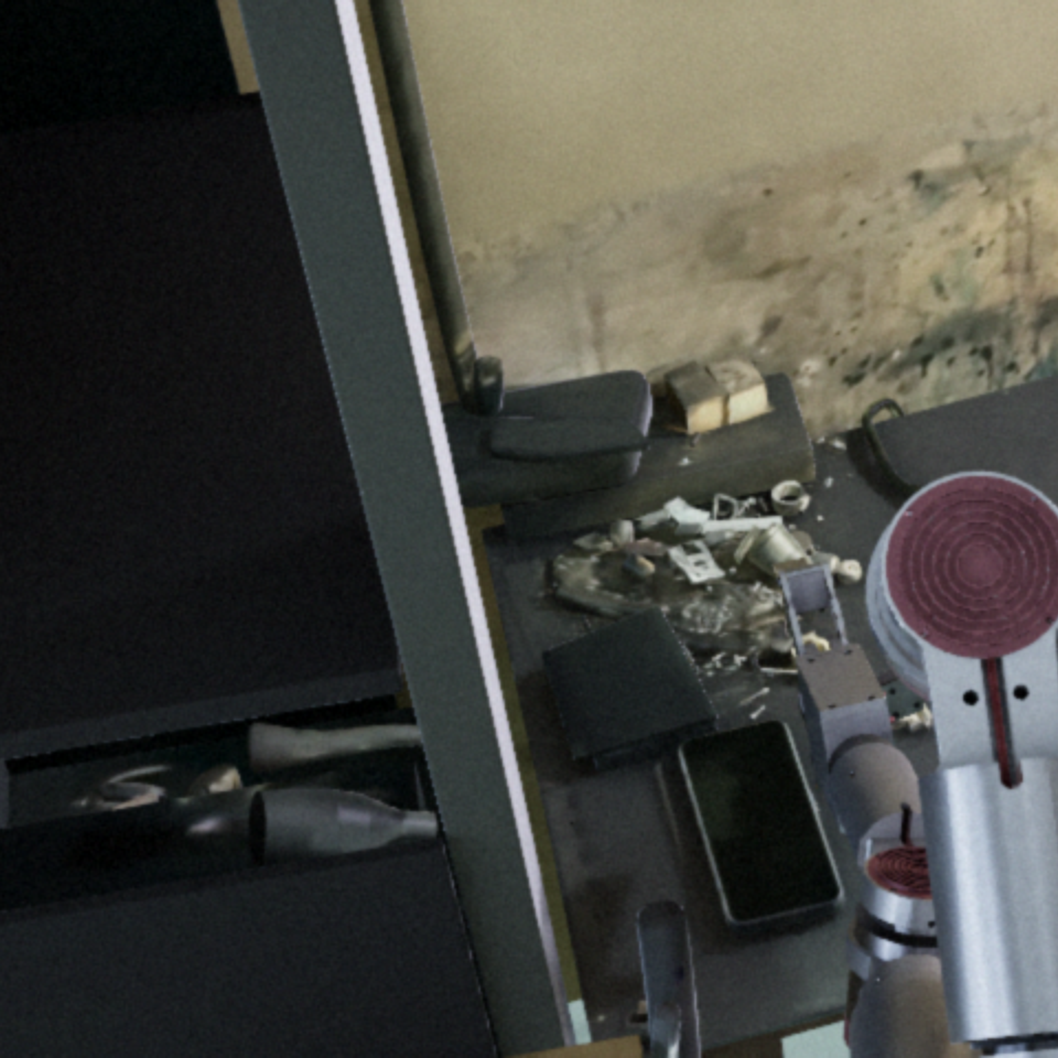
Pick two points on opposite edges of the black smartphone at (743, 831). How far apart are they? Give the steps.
Physical size ≈ 8.0 cm
Opposite edges: (703, 843), (817, 810)
Size in pixels = √((817 − 703)² + (843 − 810)²) = 119 px
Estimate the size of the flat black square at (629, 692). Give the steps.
Physical size ≈ 10.1 cm
Opposite edges: (562, 720), (694, 667)
Size in pixels = √((694 − 562)² + (720 − 667)²) = 142 px
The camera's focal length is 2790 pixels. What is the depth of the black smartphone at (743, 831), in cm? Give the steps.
Distance from the camera = focal length × physical size / size in pixels = 2790 × 8.0 / 119 = 187.6 cm
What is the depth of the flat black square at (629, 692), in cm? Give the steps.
Distance from the camera = focal length × physical size / size in pixels = 2790 × 10.1 / 142 = 198.4 cm
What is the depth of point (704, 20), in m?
1.95
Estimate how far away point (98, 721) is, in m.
1.46
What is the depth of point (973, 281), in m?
2.17
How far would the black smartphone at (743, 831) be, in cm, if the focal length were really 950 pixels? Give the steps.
Distance from the camera = focal length × physical size / size in pixels = 950 × 8.0 / 119 = 63.9 cm
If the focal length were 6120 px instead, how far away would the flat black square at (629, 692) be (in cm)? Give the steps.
Distance from the camera = focal length × physical size / size in pixels = 6120 × 10.1 / 142 = 435.3 cm
